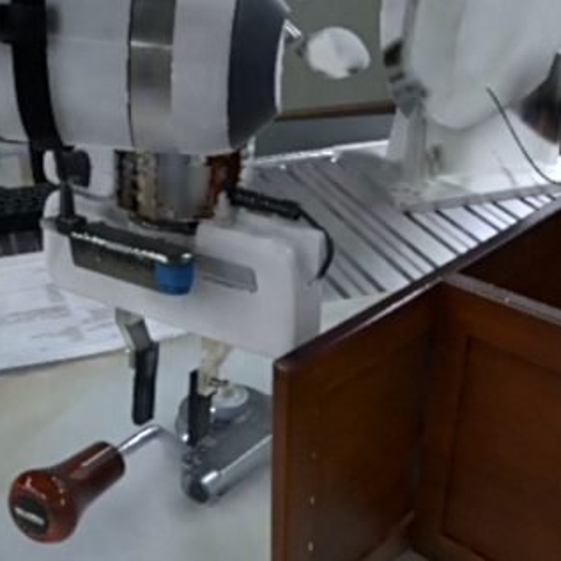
Out of the point at (163,71) and the grey mechanism near (241,422), which one is the farther away?
=> The grey mechanism near (241,422) is farther.
the camera and the point at (195,170) more than 30 centimeters apart? (yes/no)
=> Yes.
Where along the depth axis is the point at (218,80), counting from the camera?
=> Estimated at 40.7 centimeters.
More than 40 centimeters between the camera and the point at (30,558)? (yes/no)
=> Yes.
Between the point at (422,0) and the point at (476,269), which is further from where the shot was taken?
=> Looks like the point at (422,0).
If you measured straight from the grey mechanism near (241,422) to the point at (39,199) with a ruler, what would you get?
=> Somewhere around 51.1 centimeters.
How far is the point at (39,199) from where the picture was taken?
=> The camera is 106.4 centimeters from the point at (39,199).
